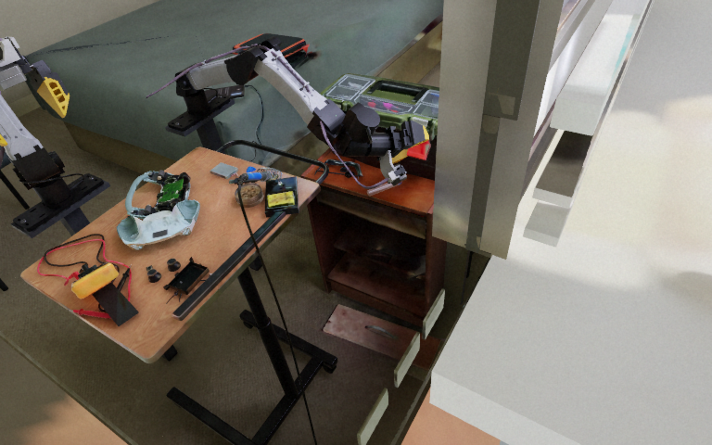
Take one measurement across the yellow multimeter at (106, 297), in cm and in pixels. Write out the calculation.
True span ≈ 11.9 cm
Edge pixels: (87, 269), (123, 323)
Apparent span = √((123 - 87)² + (323 - 269)²) = 65 px
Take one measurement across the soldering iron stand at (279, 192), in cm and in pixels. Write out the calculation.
True span ≈ 9.4 cm
Edge pixels: (276, 169), (282, 211)
Apparent span = √((282 - 276)² + (211 - 169)²) = 42 px
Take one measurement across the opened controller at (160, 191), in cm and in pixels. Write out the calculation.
True span ≈ 14.9 cm
Edge pixels: (125, 200), (190, 184)
Apparent span = √((190 - 125)² + (200 - 184)²) = 67 px
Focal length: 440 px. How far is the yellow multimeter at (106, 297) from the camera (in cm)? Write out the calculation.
Distance from the camera = focal length · true span / apparent span = 440 · 11.9 / 65 = 80.6 cm
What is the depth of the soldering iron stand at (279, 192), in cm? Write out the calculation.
Distance from the camera = focal length · true span / apparent span = 440 · 9.4 / 42 = 98.5 cm
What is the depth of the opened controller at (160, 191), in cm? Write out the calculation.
Distance from the camera = focal length · true span / apparent span = 440 · 14.9 / 67 = 97.9 cm
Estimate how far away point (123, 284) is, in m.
0.865
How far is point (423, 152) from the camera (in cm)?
113.2
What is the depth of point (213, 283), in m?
0.836
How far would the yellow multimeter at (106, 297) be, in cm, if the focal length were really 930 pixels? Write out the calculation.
Distance from the camera = focal length · true span / apparent span = 930 · 11.9 / 65 = 170.3 cm
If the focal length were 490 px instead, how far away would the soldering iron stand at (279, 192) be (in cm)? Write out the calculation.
Distance from the camera = focal length · true span / apparent span = 490 · 9.4 / 42 = 109.7 cm
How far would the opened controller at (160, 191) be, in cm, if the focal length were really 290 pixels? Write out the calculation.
Distance from the camera = focal length · true span / apparent span = 290 · 14.9 / 67 = 64.5 cm
